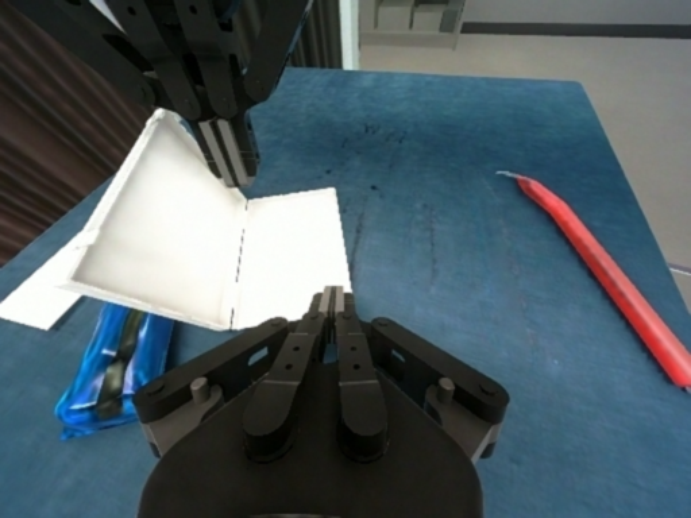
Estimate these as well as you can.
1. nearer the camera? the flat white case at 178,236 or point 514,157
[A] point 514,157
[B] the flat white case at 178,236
[B] the flat white case at 178,236
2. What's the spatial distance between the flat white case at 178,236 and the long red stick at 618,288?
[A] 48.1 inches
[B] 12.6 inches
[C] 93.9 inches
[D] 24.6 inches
[B] 12.6 inches
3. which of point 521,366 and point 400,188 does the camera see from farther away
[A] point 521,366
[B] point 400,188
[B] point 400,188
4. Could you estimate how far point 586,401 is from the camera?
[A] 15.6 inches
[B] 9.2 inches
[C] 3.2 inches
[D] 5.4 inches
[D] 5.4 inches
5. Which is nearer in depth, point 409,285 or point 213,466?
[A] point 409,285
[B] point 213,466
[B] point 213,466
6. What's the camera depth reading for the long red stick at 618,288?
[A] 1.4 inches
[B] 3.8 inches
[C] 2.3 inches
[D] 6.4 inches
[D] 6.4 inches
